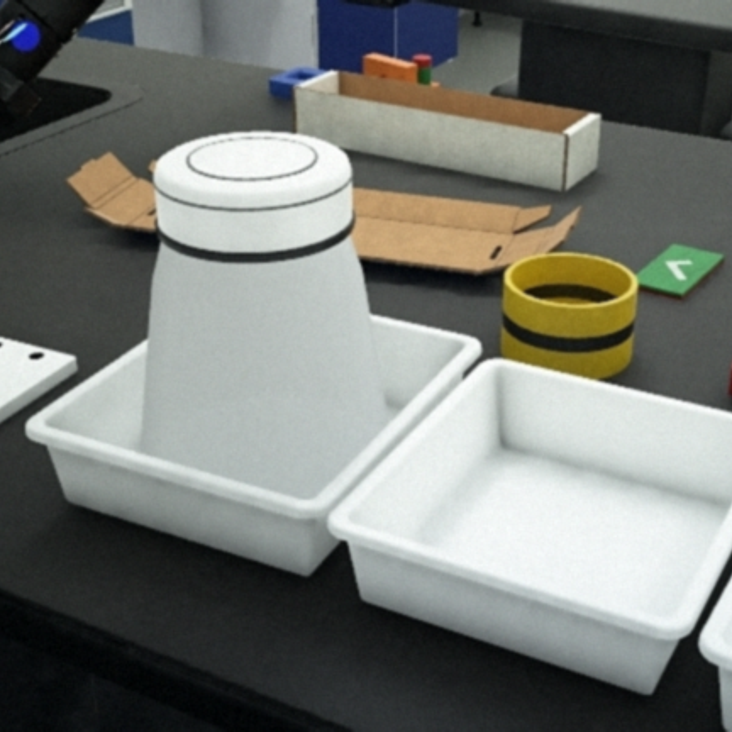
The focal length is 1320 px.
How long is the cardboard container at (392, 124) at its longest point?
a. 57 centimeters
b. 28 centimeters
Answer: b. 28 centimeters
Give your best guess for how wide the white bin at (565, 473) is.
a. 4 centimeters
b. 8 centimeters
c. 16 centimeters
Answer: c. 16 centimeters
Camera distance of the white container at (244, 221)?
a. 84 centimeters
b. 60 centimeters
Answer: b. 60 centimeters
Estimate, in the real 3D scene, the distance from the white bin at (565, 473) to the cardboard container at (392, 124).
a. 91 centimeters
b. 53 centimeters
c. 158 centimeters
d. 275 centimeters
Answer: b. 53 centimeters
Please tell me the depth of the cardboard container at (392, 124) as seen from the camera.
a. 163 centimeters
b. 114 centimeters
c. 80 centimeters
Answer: b. 114 centimeters
